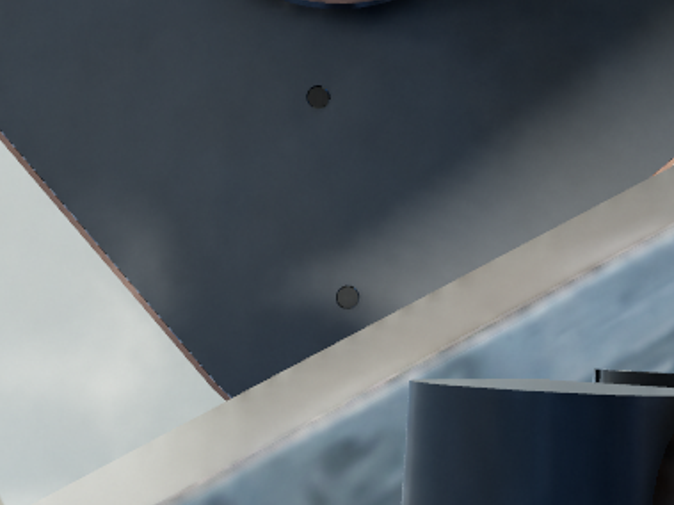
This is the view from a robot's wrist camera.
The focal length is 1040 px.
Query: How far from the camera would you say pixel <481, 365> is in cm?
Result: 11.5 cm
Query: I'd like to know which is nearer the camera: pixel <109, 383> or pixel <365, 41>.
Result: Pixel <365, 41>
Query: How much distance separates the camera from pixel <278, 9> in cm?
Result: 56.0 cm
Query: What's the depth to pixel <328, 104> in cm?
Result: 56.3 cm
Query: Along the viewing direction, how far away is pixel <356, 436> in cm?
Result: 11.4 cm
Query: Could you check if pixel <585, 299> is closer to the camera than 20 cm?
Result: Yes
Query: Report the point-to-point distance between pixel <365, 41> and pixel <109, 383>. I need it in cm.
Result: 37.9 cm
Query: need distance pixel <356, 436> to pixel <328, 104>
I need it in cm.
Result: 46.0 cm
